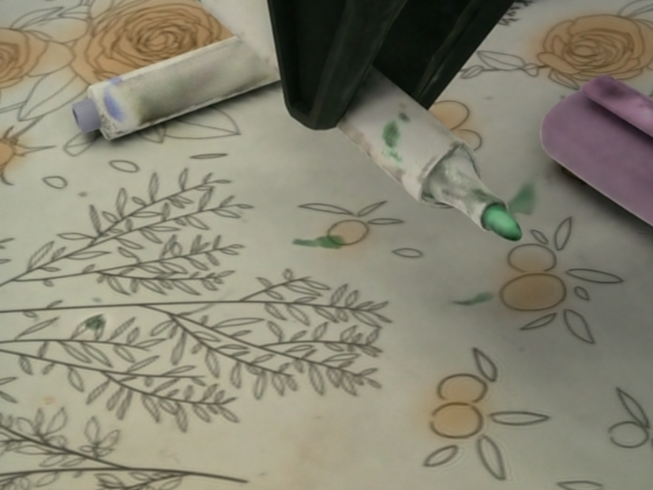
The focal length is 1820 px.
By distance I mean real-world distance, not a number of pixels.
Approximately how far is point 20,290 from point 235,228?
0.153 feet

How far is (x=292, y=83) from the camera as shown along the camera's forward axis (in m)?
0.33

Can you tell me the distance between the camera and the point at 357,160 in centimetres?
39.6

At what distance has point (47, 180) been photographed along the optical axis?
40.3 cm

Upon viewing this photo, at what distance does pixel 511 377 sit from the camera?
1.124ft

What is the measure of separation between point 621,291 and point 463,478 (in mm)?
56

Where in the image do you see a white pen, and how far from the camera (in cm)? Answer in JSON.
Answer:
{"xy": [455, 183], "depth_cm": 30.0}

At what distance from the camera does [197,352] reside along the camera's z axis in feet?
1.17

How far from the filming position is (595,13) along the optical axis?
0.43 m

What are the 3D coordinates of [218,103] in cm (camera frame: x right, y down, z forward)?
(-2.5, -3.2, 41.7)

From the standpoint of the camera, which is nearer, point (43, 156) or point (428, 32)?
point (428, 32)

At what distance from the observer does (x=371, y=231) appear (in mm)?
378

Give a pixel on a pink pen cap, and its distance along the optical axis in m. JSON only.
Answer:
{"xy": [628, 127], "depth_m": 0.370}

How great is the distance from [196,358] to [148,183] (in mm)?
57

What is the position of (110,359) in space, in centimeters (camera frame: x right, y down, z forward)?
(-4.2, 2.3, 35.8)

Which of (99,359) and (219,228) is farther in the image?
(219,228)

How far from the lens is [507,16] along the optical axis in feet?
1.41

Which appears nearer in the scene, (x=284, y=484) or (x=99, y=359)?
(x=284, y=484)

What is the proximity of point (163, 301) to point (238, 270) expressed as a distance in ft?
0.06
